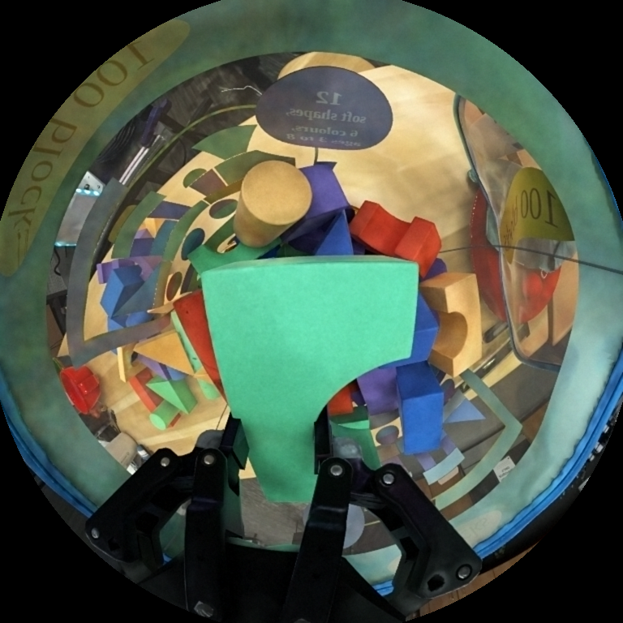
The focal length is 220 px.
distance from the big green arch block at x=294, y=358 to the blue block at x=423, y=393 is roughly 0.13 m
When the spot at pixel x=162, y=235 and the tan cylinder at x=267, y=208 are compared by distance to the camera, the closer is the tan cylinder at x=267, y=208.
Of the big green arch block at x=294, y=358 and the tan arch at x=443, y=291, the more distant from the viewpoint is the tan arch.
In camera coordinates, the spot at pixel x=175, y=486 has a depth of 0.06 m.
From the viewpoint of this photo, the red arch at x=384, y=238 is 0.19 m away.
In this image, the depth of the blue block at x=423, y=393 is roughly 0.16 m.
